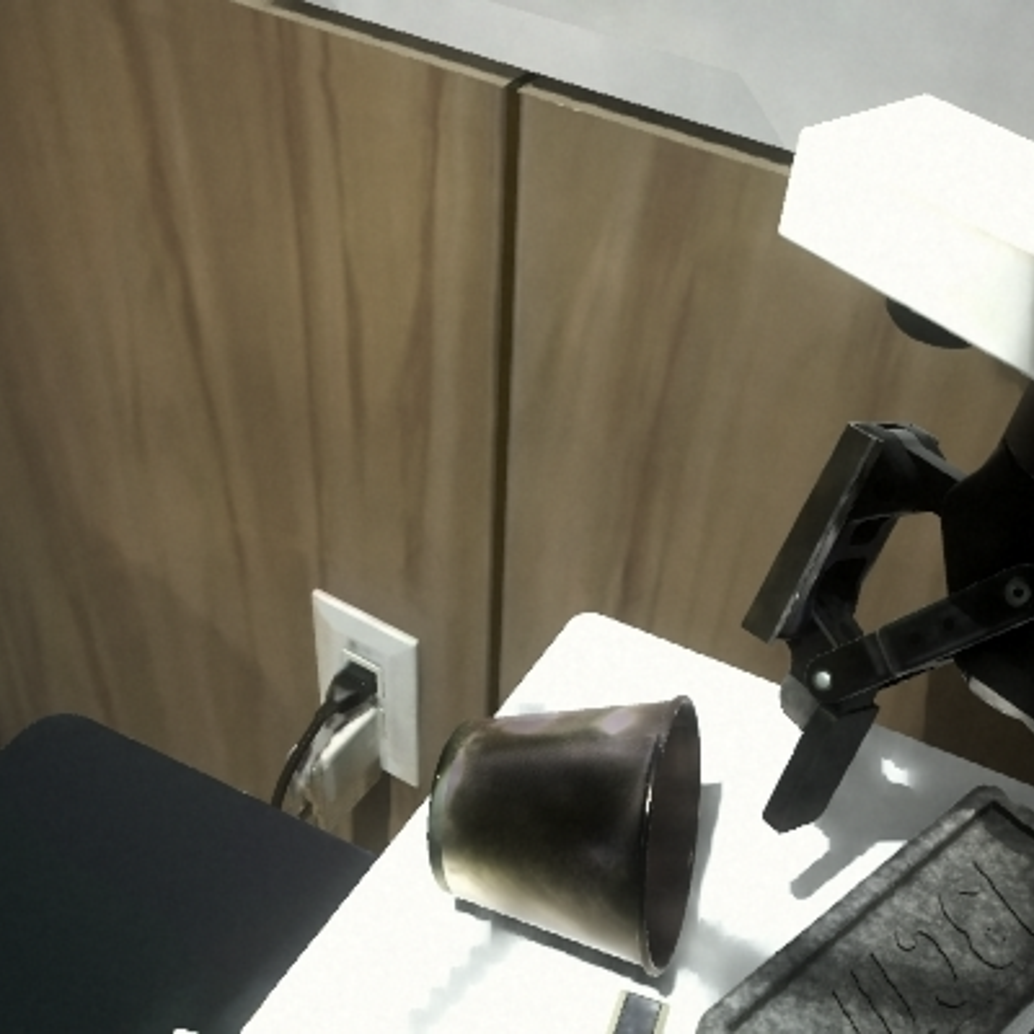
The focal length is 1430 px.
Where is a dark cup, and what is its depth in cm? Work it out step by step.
Pixel: (606, 828)
Edges: (563, 711), (563, 938)
Size in pixels = 938 - 711 = 227 px
Actual size ~ 5.8 cm
Depth = focal length * actual size / size in pixels = 1430 * 5.8 / 227 = 36.5 cm
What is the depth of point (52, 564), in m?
1.100
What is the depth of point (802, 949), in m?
0.360
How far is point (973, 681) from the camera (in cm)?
32.7
